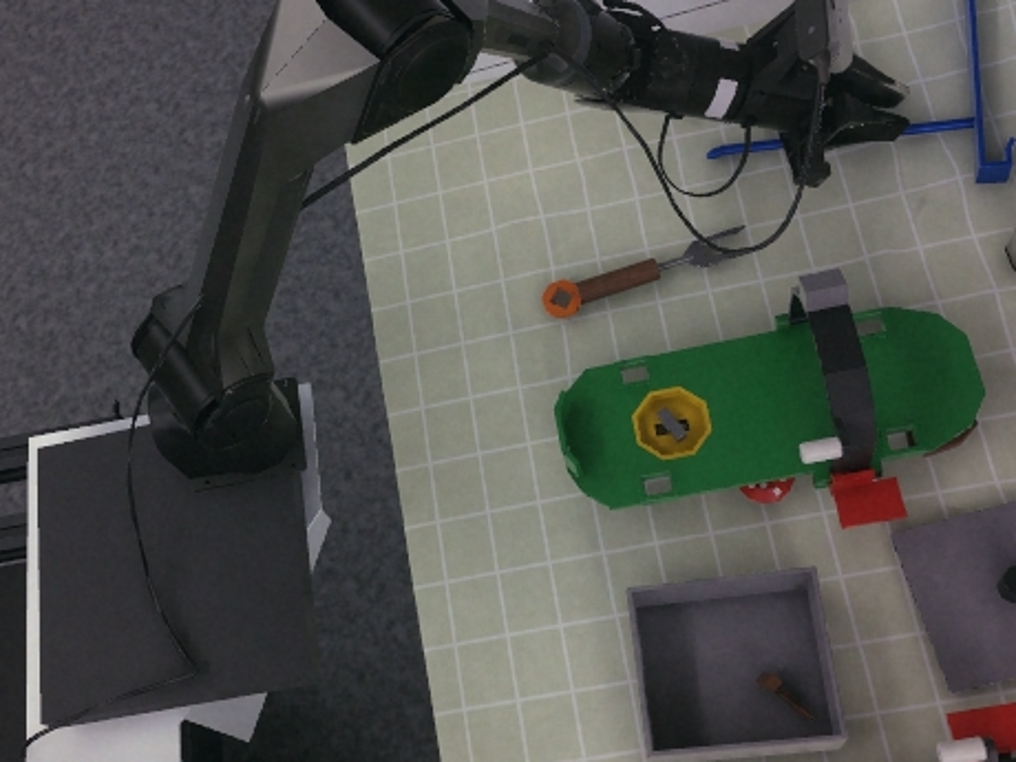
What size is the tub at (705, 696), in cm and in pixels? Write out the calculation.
Actual size ~ 12.6 cm
Opposite edges: (638, 680), (832, 656)
Size in pixels = sqrt((832 - 638)**2 + (680 - 656)**2) = 195 px
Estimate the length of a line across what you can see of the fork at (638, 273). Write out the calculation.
Actual size ~ 12.9 cm
Opposite edges: (543, 305), (704, 251)
Size in pixels = sqrt((704 - 543)**2 + (305 - 251)**2) = 170 px
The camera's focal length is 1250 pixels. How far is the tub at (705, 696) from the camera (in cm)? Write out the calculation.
Depth = focal length * actual size / size in pixels = 1250 * 12.6 / 195 = 80.8 cm
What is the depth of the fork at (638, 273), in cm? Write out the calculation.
Depth = focal length * actual size / size in pixels = 1250 * 12.9 / 170 = 94.9 cm
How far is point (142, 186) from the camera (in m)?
2.06
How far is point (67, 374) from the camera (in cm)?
196.7
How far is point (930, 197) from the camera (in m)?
0.95
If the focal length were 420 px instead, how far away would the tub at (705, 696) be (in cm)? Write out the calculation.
Depth = focal length * actual size / size in pixels = 420 * 12.6 / 195 = 27.1 cm
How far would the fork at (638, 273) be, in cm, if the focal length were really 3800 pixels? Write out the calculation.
Depth = focal length * actual size / size in pixels = 3800 * 12.9 / 170 = 288.4 cm
